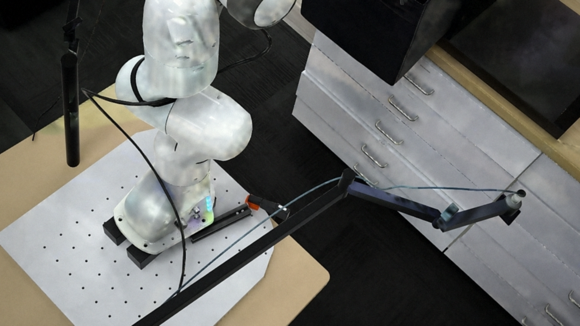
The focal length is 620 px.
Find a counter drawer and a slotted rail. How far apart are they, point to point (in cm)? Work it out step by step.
Counter drawer: at (401, 137), depth ≈ 199.5 cm
Slotted rail: at (237, 215), depth ≈ 140.1 cm
Gap across the image ≈ 51.7 cm
Depth gap = 199.5 - 140.1 = 59.4 cm
Distance = sqrt(gap across the image^2 + depth gap^2) = sqrt(51.7^2 + 59.4^2) = 78.7 cm
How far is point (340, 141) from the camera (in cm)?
226.9
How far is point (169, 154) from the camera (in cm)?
113.7
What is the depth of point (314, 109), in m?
2.247
